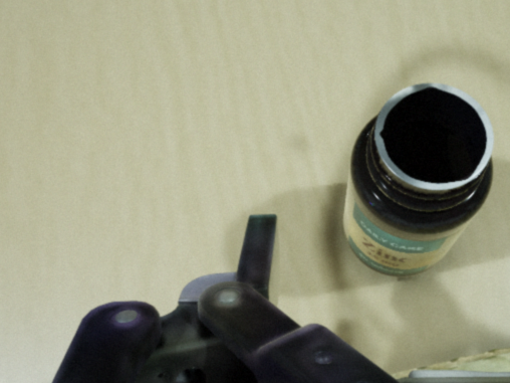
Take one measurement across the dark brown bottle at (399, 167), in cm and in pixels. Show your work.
True span ≈ 4.6 cm
Opposite edges: (358, 135), (470, 221)
Span in pixels = √((470 - 358)² + (221 - 135)²) = 141 px
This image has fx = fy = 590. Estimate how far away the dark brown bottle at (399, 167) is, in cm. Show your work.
Depth = focal length · true span / span in pixels = 590 · 4.6 / 141 = 19.2 cm
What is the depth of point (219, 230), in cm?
25.6
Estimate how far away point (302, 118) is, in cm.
27.3
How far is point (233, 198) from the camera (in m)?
0.261
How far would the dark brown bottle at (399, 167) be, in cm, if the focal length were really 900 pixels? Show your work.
Depth = focal length · true span / span in pixels = 900 · 4.6 / 141 = 29.4 cm
